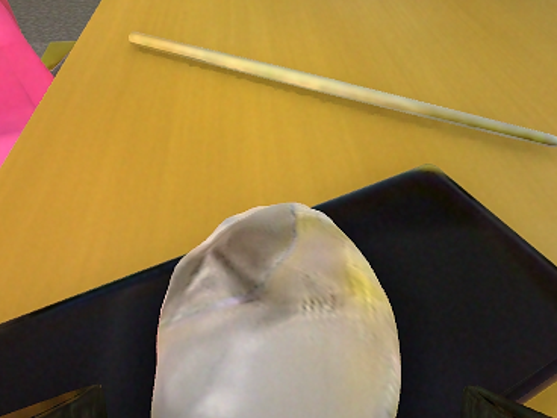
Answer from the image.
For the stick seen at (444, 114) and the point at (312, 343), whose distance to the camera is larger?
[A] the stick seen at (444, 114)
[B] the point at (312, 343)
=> [A]
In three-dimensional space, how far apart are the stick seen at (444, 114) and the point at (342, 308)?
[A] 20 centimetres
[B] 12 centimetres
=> [B]
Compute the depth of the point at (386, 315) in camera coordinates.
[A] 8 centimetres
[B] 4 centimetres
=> [A]
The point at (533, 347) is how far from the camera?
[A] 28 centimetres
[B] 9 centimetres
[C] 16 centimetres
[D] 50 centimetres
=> [B]
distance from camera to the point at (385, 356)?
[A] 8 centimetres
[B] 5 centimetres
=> [A]
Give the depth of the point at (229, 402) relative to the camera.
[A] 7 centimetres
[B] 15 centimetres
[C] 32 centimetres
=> [A]
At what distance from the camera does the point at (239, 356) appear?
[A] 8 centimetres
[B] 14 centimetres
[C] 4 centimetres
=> [A]
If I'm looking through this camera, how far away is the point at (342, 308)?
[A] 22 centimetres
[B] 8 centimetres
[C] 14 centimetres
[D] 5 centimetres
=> [B]
